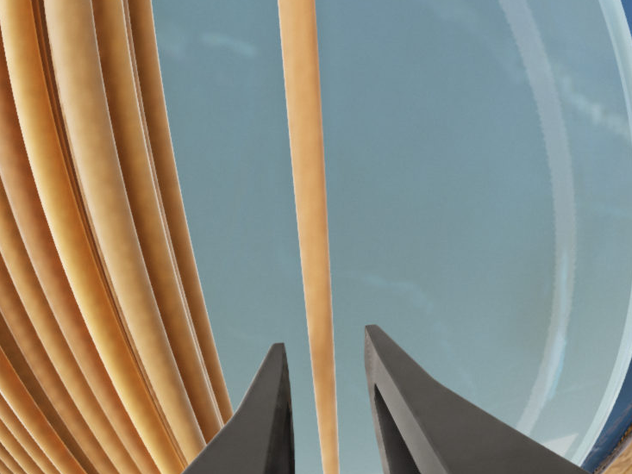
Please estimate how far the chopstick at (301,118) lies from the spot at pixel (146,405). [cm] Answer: 7.2 cm
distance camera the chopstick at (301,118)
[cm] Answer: 8.6 cm
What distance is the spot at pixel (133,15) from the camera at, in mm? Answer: 73 mm
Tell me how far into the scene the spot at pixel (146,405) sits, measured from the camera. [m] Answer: 0.095 m
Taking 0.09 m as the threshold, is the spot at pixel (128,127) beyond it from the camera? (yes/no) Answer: no
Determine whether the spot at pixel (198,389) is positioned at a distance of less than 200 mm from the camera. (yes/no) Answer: yes
